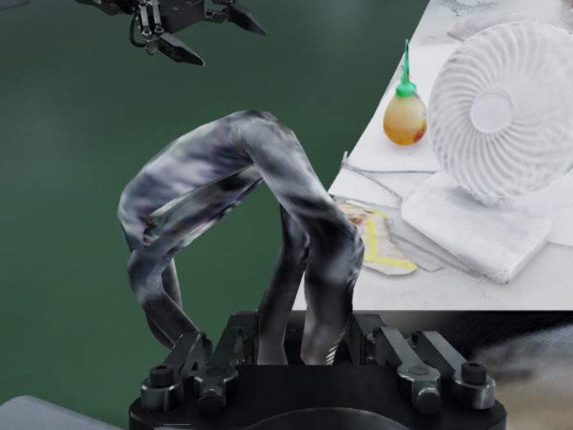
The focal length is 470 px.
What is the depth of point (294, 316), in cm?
28.2
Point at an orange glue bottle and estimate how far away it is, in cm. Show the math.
Position in the image: (407, 115)
Edge pixels: (405, 97), (405, 145)
Span in the image = 145 − 97 = 48 px
Real span ≈ 6.6 cm
Distance = focal length × real span / span in the image = 470 × 6.6 / 48 = 64.6 cm
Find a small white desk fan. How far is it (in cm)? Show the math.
Position in the image: (521, 115)
Edge pixels: (448, 251), (554, 25)
Span in the image = √((554 − 448)² + (251 − 25)²) = 250 px
Real span ≈ 22.5 cm
Distance = focal length × real span / span in the image = 470 × 22.5 / 250 = 42.3 cm
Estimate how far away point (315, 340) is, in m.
0.225
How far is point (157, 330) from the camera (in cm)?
24.1
